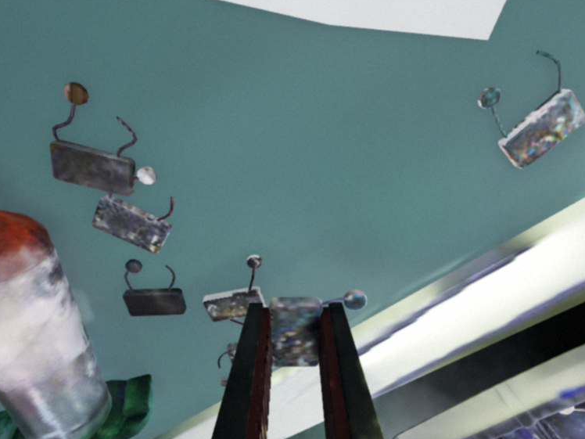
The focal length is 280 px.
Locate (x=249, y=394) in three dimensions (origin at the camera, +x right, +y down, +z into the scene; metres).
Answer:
(-0.011, 0.043, 0.068)

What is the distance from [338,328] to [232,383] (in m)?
0.034

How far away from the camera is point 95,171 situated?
114 millimetres

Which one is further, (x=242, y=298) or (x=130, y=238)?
(x=242, y=298)

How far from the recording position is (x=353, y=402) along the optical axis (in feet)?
0.218

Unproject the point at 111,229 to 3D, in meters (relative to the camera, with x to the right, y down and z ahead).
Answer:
(-0.082, 0.005, 0.127)

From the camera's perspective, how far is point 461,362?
190 mm

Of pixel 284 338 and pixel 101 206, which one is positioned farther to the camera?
pixel 101 206

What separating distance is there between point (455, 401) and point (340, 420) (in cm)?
21.0

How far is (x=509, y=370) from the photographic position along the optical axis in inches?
7.73

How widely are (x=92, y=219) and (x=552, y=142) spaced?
19.6cm

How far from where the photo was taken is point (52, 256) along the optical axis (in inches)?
4.81

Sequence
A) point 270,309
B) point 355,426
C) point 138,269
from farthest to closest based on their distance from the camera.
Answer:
point 138,269 → point 270,309 → point 355,426

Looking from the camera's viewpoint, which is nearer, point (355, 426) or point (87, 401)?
point (355, 426)

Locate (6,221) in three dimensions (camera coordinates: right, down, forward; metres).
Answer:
(-0.111, 0.001, 0.109)

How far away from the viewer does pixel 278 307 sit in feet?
0.299

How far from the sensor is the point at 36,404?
0.131 meters

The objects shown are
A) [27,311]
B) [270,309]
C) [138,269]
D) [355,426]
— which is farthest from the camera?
[138,269]

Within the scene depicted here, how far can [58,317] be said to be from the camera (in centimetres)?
12.6

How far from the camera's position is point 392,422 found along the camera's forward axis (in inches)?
8.91

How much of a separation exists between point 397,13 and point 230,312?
0.494ft

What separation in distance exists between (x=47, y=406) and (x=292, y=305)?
0.458 ft
